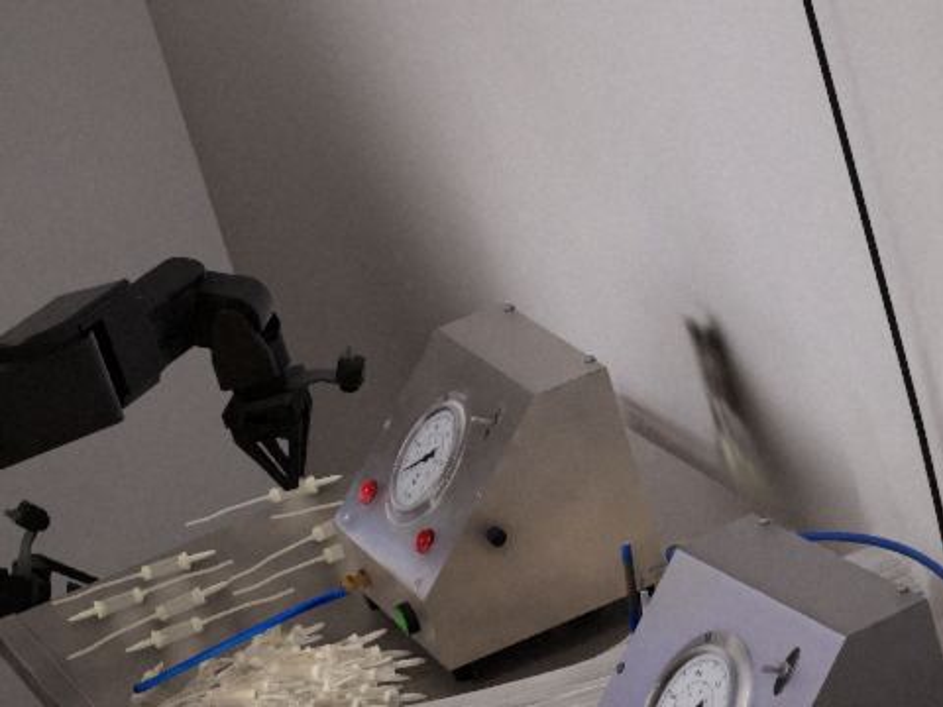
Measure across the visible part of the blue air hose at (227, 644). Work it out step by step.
True size ≈ 21.6 cm
Opposite edges: (133, 689), (343, 589)
Size in pixels = √((343 − 133)² + (689 − 589)²) = 233 px
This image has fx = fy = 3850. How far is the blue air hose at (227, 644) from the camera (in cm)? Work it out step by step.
Distance from the camera = focal length × true size / size in pixels = 3850 × 21.6 / 233 = 356.9 cm
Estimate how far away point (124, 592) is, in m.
3.75
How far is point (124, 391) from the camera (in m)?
3.50
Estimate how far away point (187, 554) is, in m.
3.79
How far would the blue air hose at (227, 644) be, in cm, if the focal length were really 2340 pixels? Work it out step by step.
Distance from the camera = focal length × true size / size in pixels = 2340 × 21.6 / 233 = 216.9 cm
